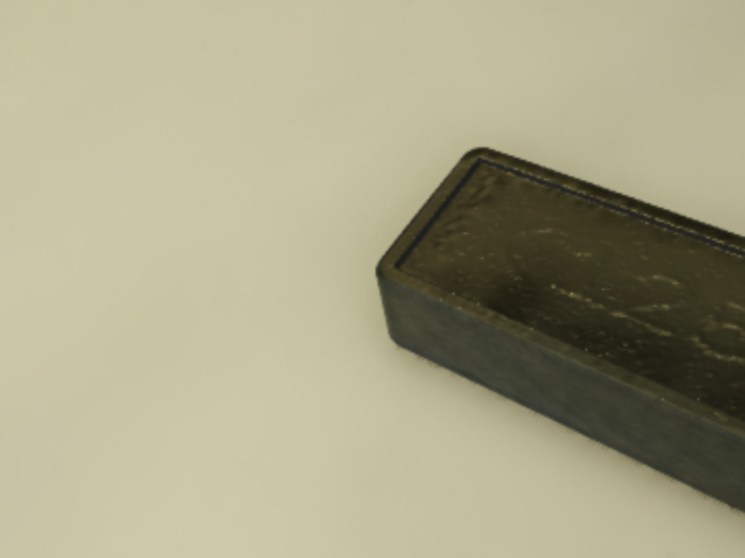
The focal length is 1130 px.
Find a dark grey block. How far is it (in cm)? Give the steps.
Position in the image: (594, 351)
Opposite edges: (630, 458), (722, 228)
Apparent size = √((722 - 630)² + (458 - 228)²) = 248 px
Physical size ≈ 5.7 cm
Depth = focal length · physical size / apparent size = 1130 · 5.7 / 248 = 26.0 cm
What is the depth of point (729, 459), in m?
0.233
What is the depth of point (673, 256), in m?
0.263
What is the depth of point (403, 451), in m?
0.272
